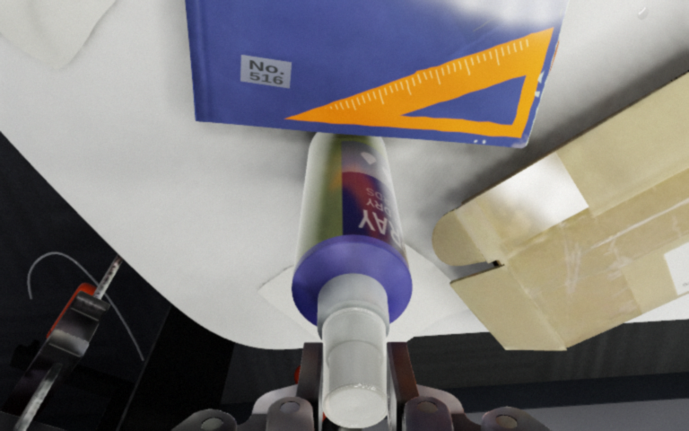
Query: Please tell me the depth of point <556, 250> as seen from the camera.
Result: About 0.283 meters.
Query: How do point <615, 335> and the brown cardboard box at <624, 240> compare, which is closer to the camera?
Result: The brown cardboard box at <624, 240>.
Query: Tell me if the bottle at <335, 274> is beyond 0.089 meters from the camera. Write 1 for yes and 0 for no.
Result: 1
Query: Let me know the depth of point <510, 283>.
Result: About 0.297 meters.
Query: What's the as-the-crow-flies distance from the bottle at <335, 274> to the brown cardboard box at <624, 240>?
Result: About 0.188 meters.
Query: Please determine whether point <186, 361> is closer to the camera than point <479, 414>. Write 1 for yes and 0 for no.
Result: 1
Query: Work out how far point <615, 335> is from point <510, 283>.
Result: About 1.345 meters.
